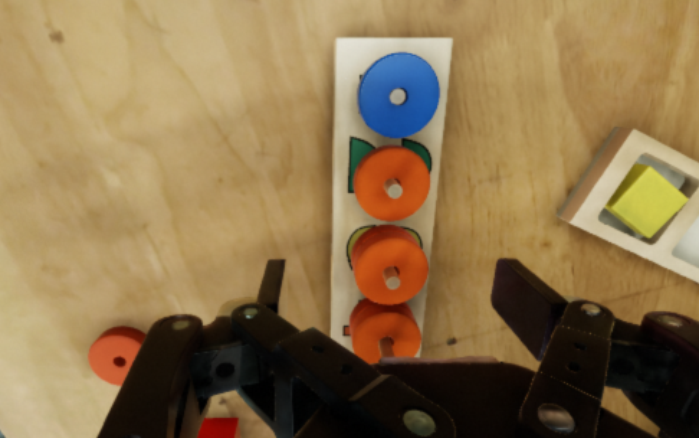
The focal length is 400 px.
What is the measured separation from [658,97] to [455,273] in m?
0.135

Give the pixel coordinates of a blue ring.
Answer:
(373,114)

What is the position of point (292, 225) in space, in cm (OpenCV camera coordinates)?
(-3.2, 0.4, 21.7)

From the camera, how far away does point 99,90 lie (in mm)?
185

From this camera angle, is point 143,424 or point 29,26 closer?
point 143,424

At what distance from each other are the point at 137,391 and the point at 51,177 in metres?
0.170

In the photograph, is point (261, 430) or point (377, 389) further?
point (261, 430)

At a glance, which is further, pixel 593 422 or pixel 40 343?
pixel 40 343

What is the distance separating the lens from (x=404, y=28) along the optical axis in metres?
0.192

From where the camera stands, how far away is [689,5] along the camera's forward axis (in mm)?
203

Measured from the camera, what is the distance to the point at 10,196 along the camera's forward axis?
19.5 centimetres

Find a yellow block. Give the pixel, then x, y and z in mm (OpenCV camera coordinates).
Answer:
(640,188), at (148, -16, 214)

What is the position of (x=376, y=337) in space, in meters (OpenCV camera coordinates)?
(0.013, 0.062, 0.206)

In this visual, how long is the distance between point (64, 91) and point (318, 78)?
12.4 cm

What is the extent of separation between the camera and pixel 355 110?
0.189 metres

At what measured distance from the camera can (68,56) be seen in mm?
179

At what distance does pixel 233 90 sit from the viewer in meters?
0.191

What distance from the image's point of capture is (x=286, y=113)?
0.198 m

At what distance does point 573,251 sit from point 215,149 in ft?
0.688

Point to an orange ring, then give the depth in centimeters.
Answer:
(413, 189), 19.4 centimeters
